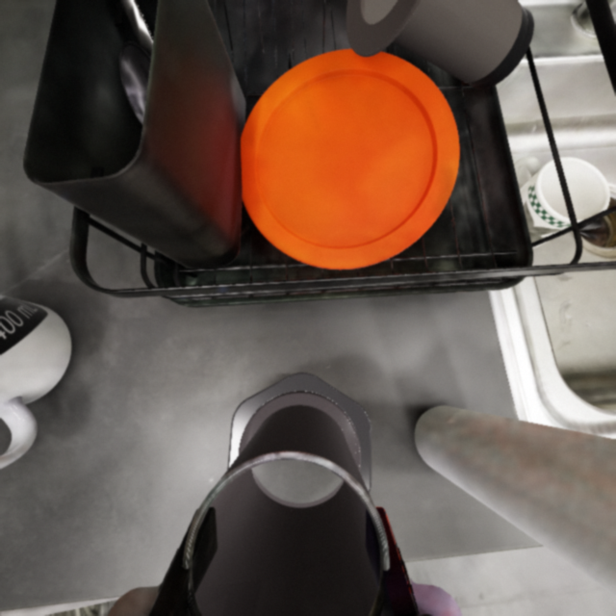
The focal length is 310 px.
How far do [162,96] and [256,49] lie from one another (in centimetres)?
24.2

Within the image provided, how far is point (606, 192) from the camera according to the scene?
340 millimetres

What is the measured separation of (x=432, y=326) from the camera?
270 mm

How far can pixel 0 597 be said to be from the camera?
0.224 m

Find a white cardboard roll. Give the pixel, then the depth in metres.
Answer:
(525, 474), 0.130 metres

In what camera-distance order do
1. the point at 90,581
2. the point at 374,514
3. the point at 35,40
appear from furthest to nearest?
the point at 35,40 > the point at 90,581 > the point at 374,514

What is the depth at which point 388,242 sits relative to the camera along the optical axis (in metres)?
0.215

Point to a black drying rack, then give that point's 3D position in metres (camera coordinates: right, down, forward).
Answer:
[279,287], at (-0.014, -0.010, 0.149)

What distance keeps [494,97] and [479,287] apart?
0.171 m

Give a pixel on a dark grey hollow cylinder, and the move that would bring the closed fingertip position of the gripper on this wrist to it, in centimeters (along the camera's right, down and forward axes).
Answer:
(316,562), offset (1.0, 3.1, 1.5)

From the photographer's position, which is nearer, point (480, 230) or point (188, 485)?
point (188, 485)

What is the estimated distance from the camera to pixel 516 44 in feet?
0.732

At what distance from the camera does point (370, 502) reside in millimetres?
96

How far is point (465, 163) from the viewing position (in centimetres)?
28.0

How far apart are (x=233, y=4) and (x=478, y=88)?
263 mm

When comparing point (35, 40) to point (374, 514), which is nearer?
point (374, 514)

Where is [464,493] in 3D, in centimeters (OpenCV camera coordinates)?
(12.4, 14.7, 24.3)

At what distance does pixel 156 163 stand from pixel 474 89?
29.9 cm

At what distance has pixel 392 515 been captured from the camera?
0.239 meters

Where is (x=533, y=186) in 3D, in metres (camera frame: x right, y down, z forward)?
(0.255, -0.137, 0.345)
